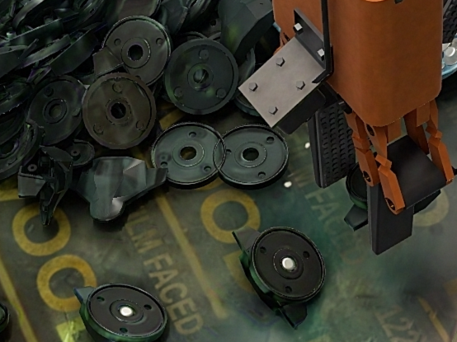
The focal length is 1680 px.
| grip width for the round cover located at <194, 140> | 4.4 centimeters |
| camera range to the round cover located at <194, 140> | 96.9 centimeters |
